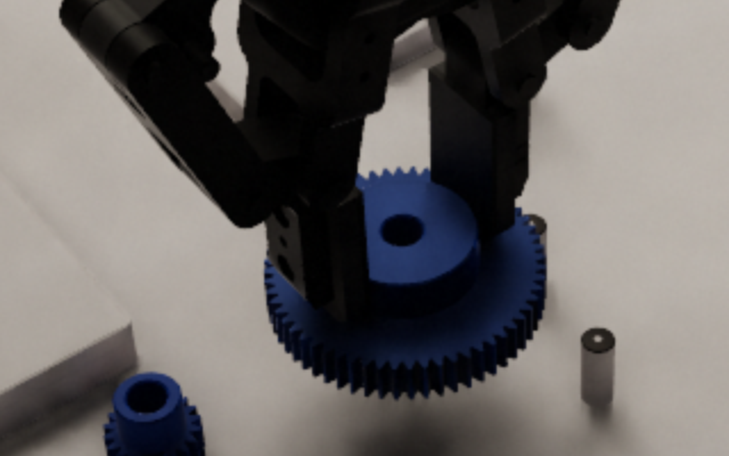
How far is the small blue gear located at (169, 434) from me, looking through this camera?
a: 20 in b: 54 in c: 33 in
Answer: a
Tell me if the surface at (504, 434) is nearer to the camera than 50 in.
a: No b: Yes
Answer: b
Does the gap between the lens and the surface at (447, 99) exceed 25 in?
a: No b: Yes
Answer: a
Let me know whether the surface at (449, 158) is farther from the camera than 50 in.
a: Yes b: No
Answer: b
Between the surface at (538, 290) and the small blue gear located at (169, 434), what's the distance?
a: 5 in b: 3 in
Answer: b
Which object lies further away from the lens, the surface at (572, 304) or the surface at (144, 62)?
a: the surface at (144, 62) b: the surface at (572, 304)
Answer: b
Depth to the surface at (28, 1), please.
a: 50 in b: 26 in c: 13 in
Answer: b
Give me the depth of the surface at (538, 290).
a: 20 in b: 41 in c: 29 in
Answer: a
